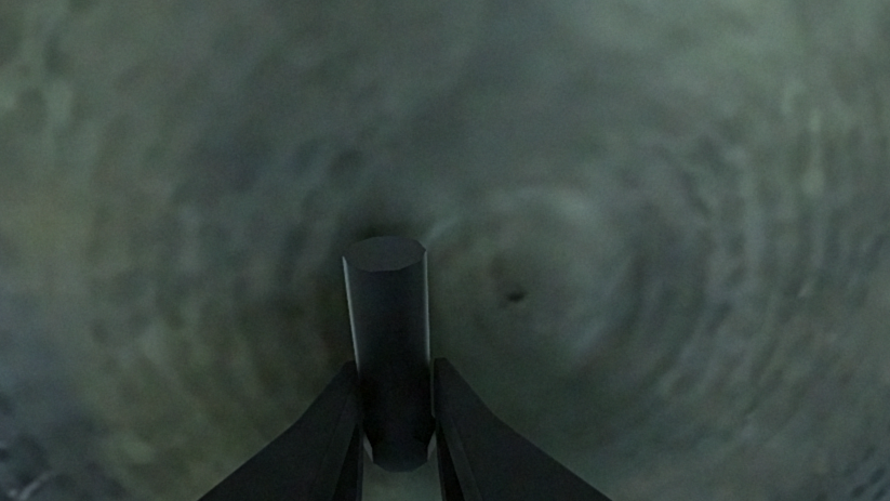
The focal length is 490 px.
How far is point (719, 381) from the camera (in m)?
0.130
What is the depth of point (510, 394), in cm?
14.2
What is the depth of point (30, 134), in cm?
6.2
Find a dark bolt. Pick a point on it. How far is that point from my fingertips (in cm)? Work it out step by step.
Where the fingertips would meet: pixel (397, 378), depth ~ 11.7 cm
Dark bolt: pixel (395, 292), depth ~ 8.8 cm
Forward = object depth - fingertip depth = 8.8 - 11.7 = -2.9 cm
Right of the fingertips ~ 0.1 cm
Down from the fingertips ~ -2.0 cm
Distance = sqrt(forward**2 + right**2 + down**2) = sqrt((-2.9)**2 + 0.1**2 + (-2.0)**2) = 3.5 cm
